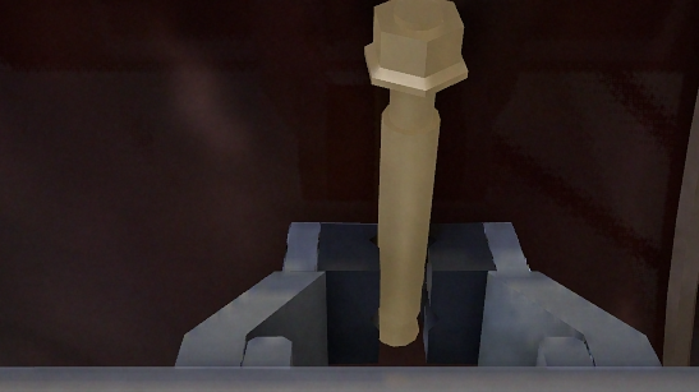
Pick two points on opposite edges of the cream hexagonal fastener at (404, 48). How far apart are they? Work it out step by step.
Real span ≈ 1.3 cm
Endpoints: (364, 48), (461, 48)
Span in the image = 461 - 364 = 97 px
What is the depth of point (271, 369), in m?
0.079
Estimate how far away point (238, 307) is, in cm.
10.1
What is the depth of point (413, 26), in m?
0.089
